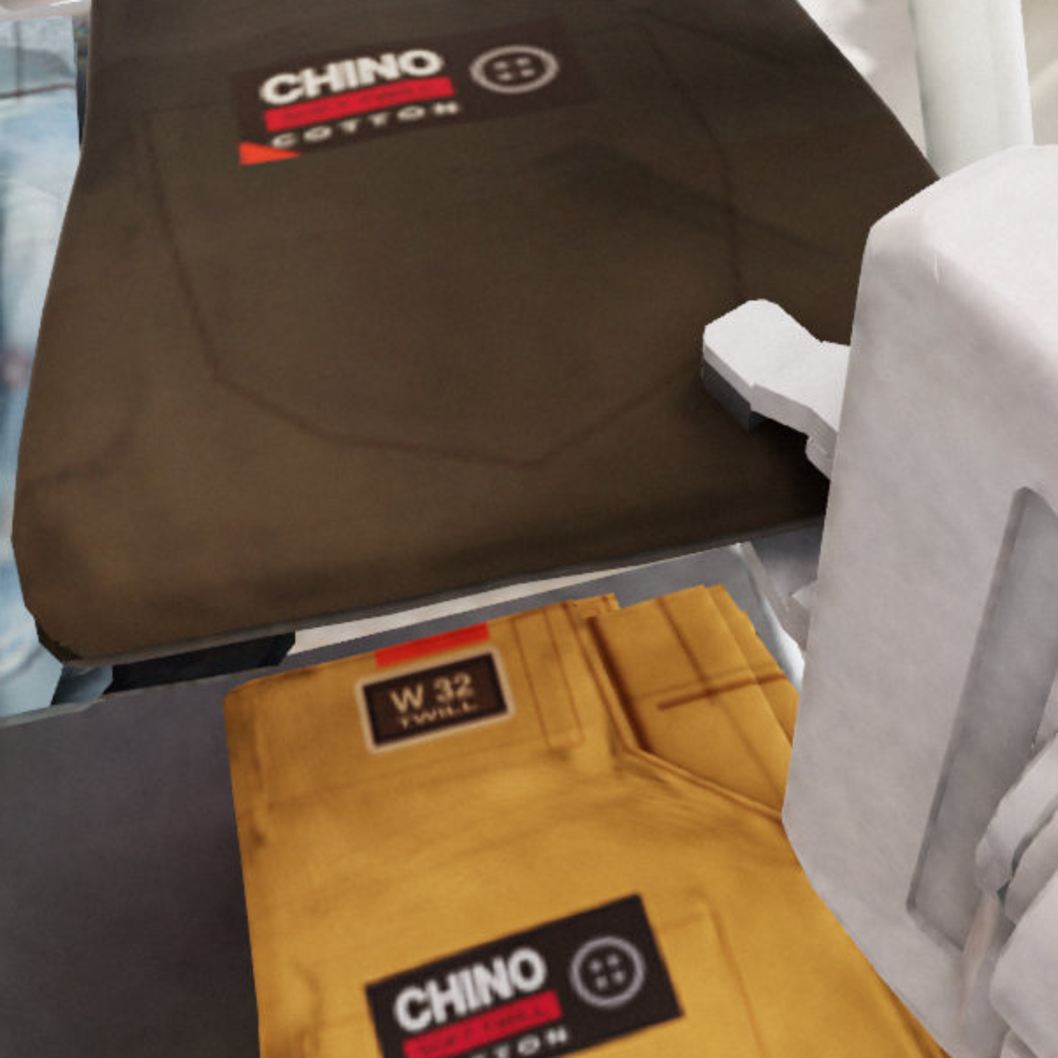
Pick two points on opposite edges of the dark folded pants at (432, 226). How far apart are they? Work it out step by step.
Real size ≈ 19.5 cm
Opposite edges: (45, 298), (912, 138)
Size in pixels = √((912 − 45)² + (298 − 138)²) = 882 px
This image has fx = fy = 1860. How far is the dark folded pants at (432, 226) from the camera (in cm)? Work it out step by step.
Depth = focal length × real size / size in pixels = 1860 × 19.5 / 882 = 41.1 cm
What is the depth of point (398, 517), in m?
0.355
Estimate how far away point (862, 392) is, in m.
0.303
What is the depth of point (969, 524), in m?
0.294
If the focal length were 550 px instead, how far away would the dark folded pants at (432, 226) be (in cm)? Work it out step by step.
Depth = focal length × real size / size in pixels = 550 × 19.5 / 882 = 12.2 cm
